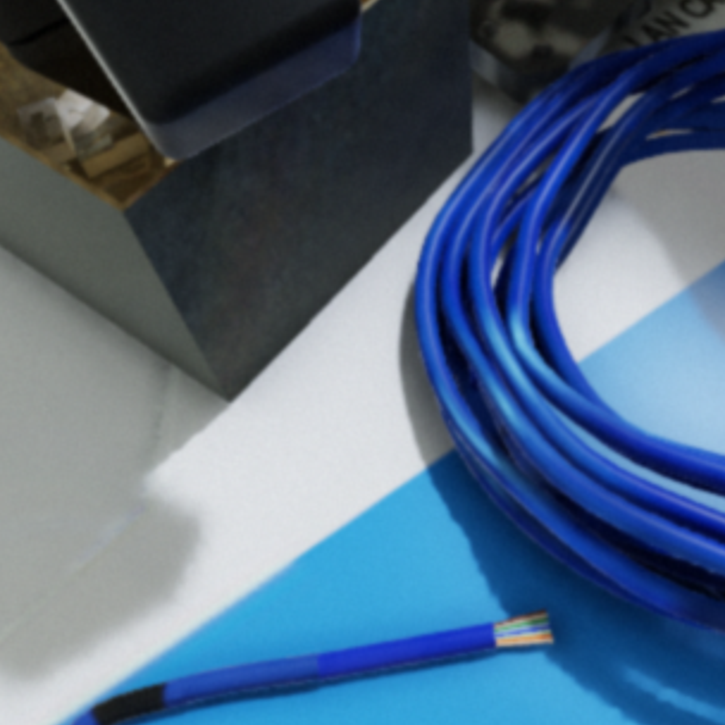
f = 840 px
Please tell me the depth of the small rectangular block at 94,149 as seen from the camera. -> About 287 mm.
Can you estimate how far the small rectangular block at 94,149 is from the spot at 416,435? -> About 145 mm.
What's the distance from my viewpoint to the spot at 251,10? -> About 142 mm.
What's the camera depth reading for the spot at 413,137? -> About 242 mm.
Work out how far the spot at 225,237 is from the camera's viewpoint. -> About 202 mm.
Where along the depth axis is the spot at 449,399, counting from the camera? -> About 212 mm.
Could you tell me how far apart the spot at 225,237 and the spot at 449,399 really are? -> About 66 mm.
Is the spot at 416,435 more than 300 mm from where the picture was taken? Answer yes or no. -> No.
